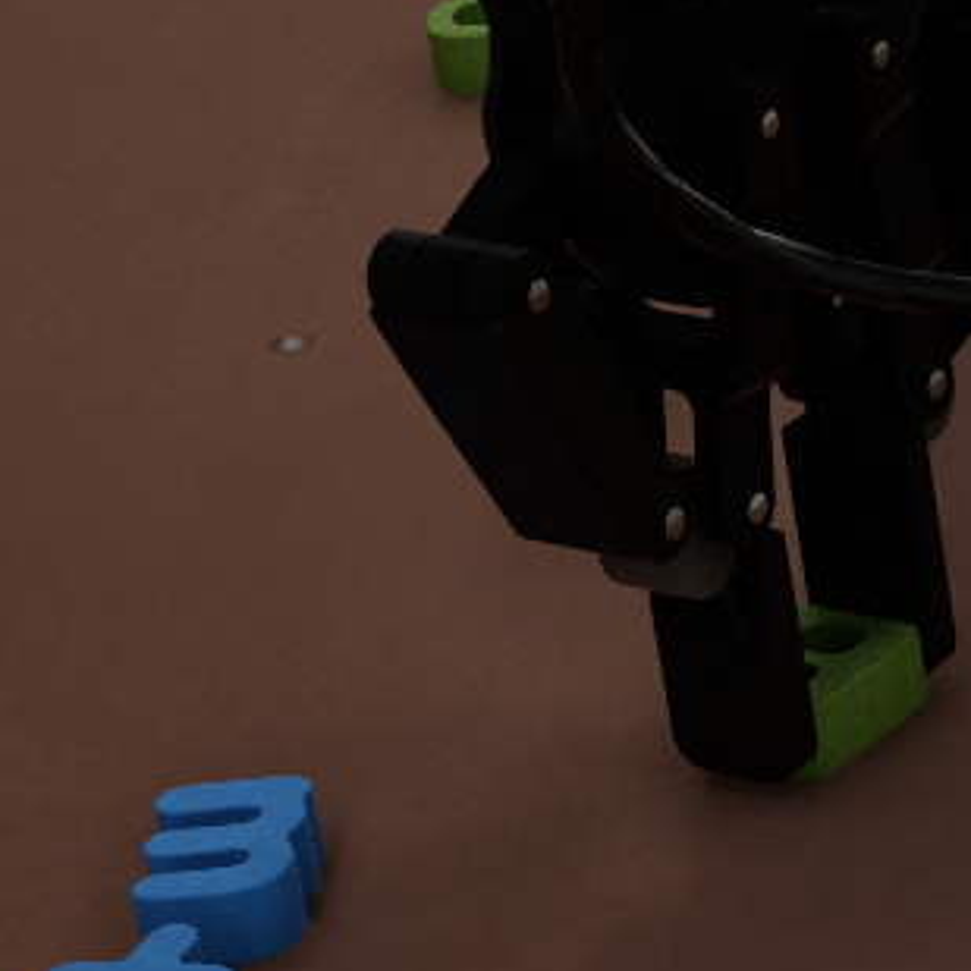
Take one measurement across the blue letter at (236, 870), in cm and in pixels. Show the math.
Physical size ≈ 2.4 cm
Endpoints: (148, 870), (317, 870)
Size in pixels = 317 - 148 = 169 px
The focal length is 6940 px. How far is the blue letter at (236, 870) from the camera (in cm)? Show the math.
Depth = focal length × physical size / size in pixels = 6940 × 2.4 / 169 = 98.6 cm
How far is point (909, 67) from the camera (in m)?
0.99
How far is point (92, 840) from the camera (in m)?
1.03
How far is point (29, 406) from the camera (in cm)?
118.4
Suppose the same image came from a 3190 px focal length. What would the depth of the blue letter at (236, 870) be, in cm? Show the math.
Depth = focal length × physical size / size in pixels = 3190 × 2.4 / 169 = 45.3 cm
